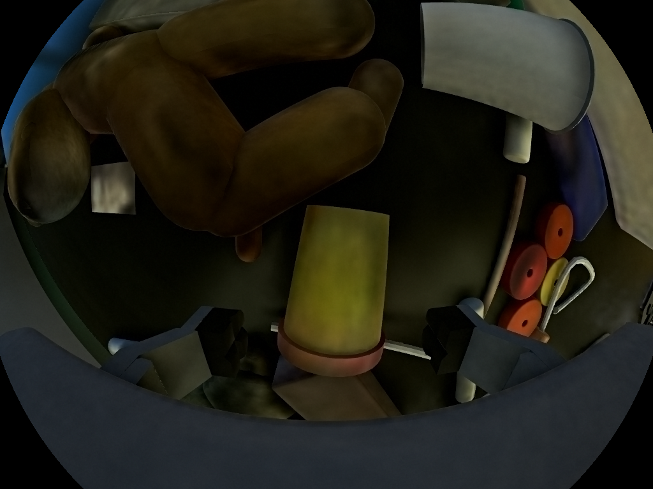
What's the depth to the wooden stick at 517,191? 99mm.
What's the depth to the yellow tapered cylinder at 333,346? 77mm.
What's the depth to the orange disc at 553,233? 98mm.
What's the depth to the white cup at 530,71? 43mm.
